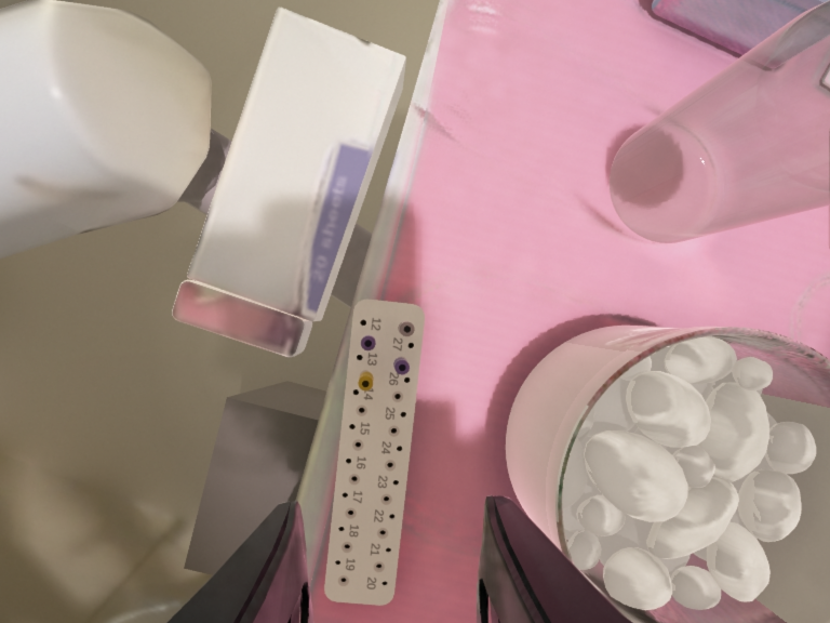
Input: How far should the end effector advance along its axis to be level with the cotton pellets at column 656, row 475 in millimetres? Digits only.
Output: 34
Input: Is the cotton pellets at column 656, row 475 on the gripper's right or left side?
Output: right
Input: I need to know whether the white block holder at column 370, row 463 is less than 140mm from the hand's fingertips.
Output: yes
Input: Exercise: find the lateral displacement from the fingertips to the white box at column 306, row 89. (Unit: millimetres)
Output: 24 left
Input: State the distance between the gripper fingertips and the cotton pellet at column 713, row 352. (Unit: millimetres) Digits only.
Output: 95
Input: Say the move that gets the fingers lined up with the point at column 726, row 539. (Unit: millimetres)
Output: 82 right, then 38 down
Input: Is the gripper going to be short of the white box at column 306, row 89 even after moving 60mm in the direction it points?
Output: yes
